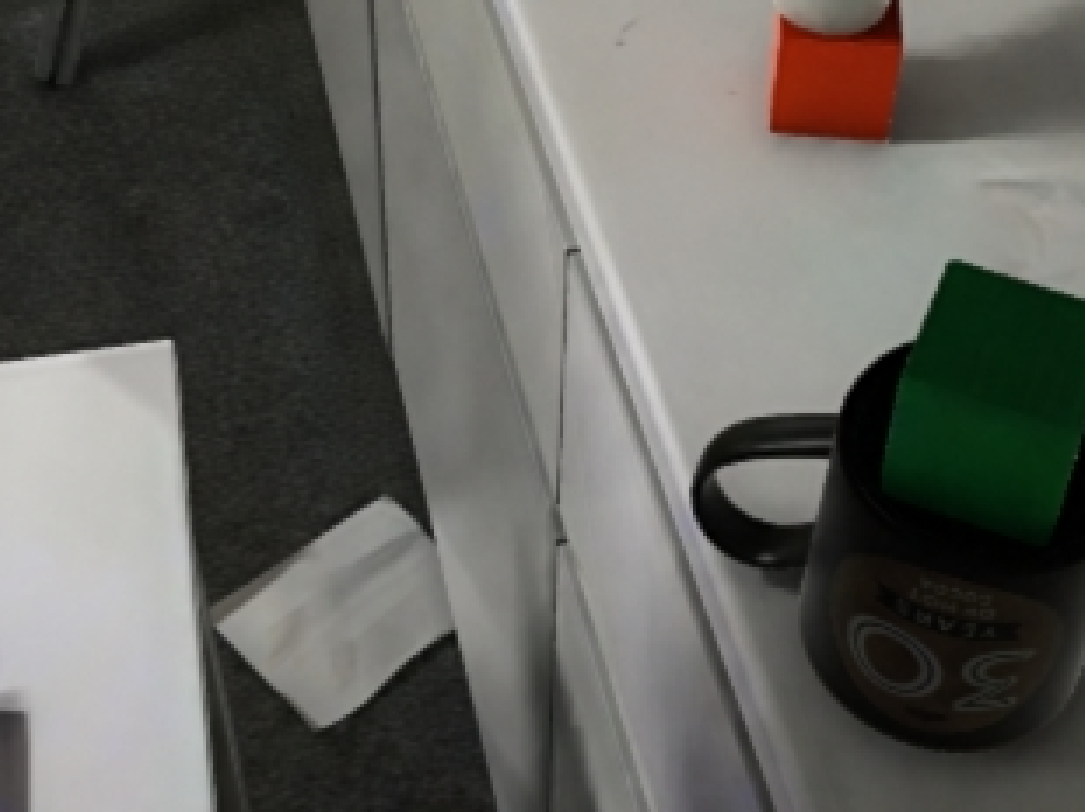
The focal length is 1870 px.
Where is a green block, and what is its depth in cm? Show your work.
Position in the image: (1013, 355)
Opposite edges: (957, 517), (1030, 283)
Size in pixels = √((1030 - 957)² + (517 - 283)²) = 245 px
True size ≈ 6.8 cm
Depth = focal length · true size / size in pixels = 1870 · 6.8 / 245 = 51.9 cm
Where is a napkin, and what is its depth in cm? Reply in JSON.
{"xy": [365, 582], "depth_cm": 162.2}
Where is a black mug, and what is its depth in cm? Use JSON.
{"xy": [1006, 659], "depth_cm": 52.6}
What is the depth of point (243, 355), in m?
1.815
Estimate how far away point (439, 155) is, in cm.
116.0
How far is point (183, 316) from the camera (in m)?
1.845
